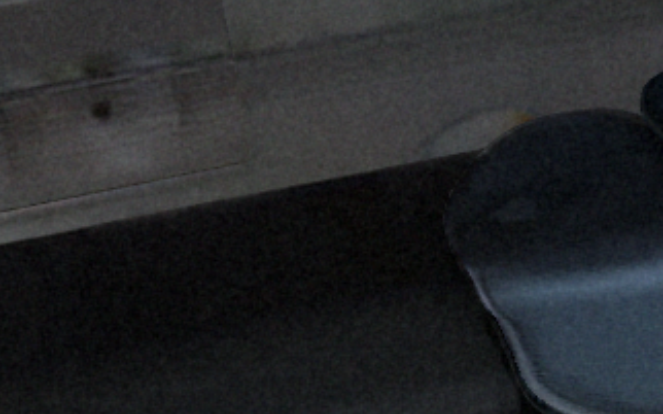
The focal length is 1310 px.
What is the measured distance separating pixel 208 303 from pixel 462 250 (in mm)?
86

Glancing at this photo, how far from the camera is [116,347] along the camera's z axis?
41.3cm

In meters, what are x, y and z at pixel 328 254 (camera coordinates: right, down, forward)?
(-0.001, 0.017, 0.467)

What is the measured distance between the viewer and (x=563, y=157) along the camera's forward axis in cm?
51.1

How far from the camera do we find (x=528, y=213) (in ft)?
1.514

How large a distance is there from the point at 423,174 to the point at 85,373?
0.191m

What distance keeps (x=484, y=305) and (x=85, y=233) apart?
0.204 meters

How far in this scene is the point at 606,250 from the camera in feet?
1.347

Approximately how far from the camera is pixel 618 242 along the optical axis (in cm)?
41.7

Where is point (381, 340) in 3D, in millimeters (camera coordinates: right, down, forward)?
(15, 39, 383)

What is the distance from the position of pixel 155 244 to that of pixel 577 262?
173 mm

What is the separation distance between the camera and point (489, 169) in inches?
20.09

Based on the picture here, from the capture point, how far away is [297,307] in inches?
16.62

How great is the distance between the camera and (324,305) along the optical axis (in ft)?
1.379
